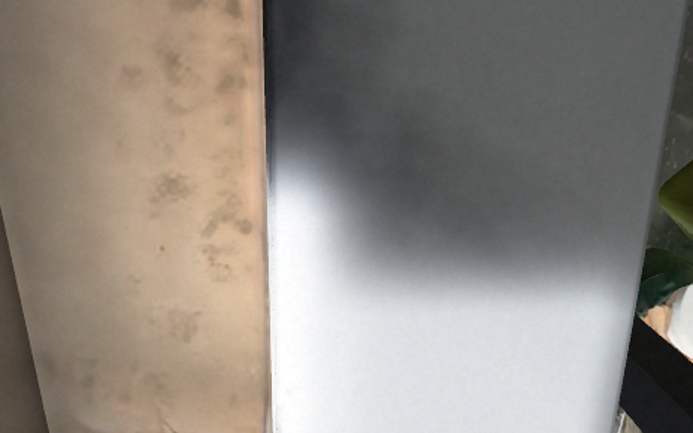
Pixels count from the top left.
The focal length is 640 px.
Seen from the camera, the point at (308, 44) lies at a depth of 134 millimeters.
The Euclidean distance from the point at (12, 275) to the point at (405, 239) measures 93 millimeters.
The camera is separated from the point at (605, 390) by 170 millimeters.
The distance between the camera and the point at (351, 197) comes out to 146 millimeters.
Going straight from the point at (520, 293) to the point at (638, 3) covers 71 millimeters.
